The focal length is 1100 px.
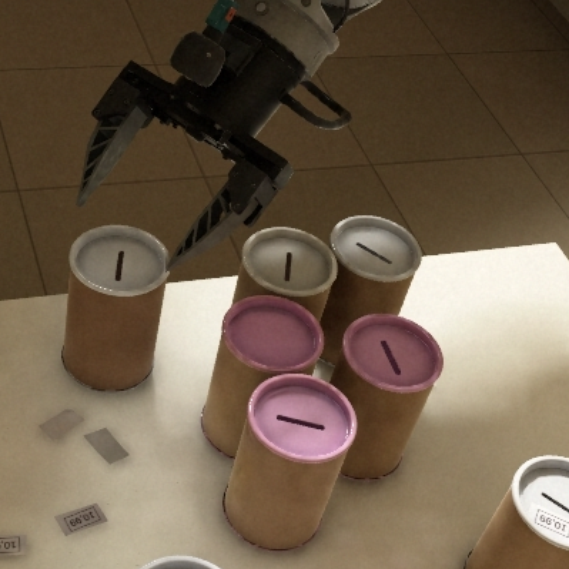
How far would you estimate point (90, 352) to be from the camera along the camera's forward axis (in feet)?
2.635

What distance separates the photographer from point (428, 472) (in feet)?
2.751

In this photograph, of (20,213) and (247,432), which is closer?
(247,432)

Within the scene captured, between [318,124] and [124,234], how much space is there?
0.554 ft

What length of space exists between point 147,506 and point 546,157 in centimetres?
195.6

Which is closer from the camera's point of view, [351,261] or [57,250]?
[351,261]

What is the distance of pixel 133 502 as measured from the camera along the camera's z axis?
0.767 metres

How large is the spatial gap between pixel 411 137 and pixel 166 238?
692 millimetres

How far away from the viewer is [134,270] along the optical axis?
78.6cm

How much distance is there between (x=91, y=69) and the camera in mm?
2445

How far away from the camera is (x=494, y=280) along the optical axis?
1014 millimetres

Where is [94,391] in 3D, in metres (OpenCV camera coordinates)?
(-0.144, 0.081, 0.830)

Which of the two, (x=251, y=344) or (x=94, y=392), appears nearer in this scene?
(x=251, y=344)

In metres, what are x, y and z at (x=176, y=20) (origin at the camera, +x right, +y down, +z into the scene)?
(-0.262, -0.636, 2.654)

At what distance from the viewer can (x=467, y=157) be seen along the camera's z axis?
2479mm

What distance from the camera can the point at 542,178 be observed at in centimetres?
247.6

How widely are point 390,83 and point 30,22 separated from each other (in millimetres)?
854
